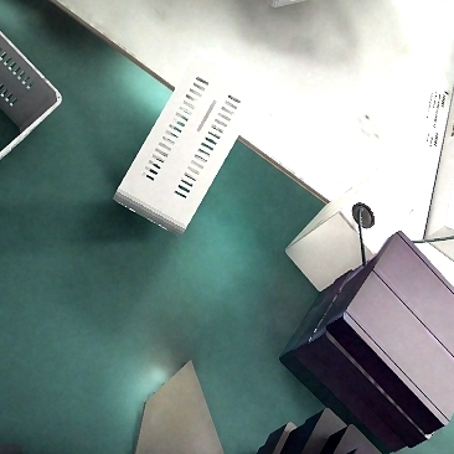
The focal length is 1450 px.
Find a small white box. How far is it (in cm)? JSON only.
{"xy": [331, 226], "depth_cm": 124.1}
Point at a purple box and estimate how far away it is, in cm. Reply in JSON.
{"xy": [396, 308], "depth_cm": 119.6}
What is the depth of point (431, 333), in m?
1.209
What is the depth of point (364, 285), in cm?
118.3
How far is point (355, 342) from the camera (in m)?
1.157
